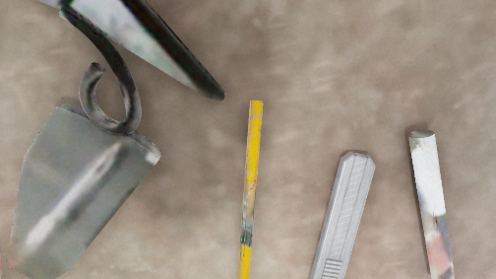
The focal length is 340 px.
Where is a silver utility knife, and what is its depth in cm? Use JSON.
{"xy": [330, 247], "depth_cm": 22.3}
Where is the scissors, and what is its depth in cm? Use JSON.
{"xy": [97, 10], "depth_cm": 18.6}
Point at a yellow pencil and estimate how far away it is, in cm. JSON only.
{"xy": [250, 195], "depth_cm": 21.3}
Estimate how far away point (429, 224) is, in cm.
21.5
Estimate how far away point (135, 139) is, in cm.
20.1
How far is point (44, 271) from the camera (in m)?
0.22
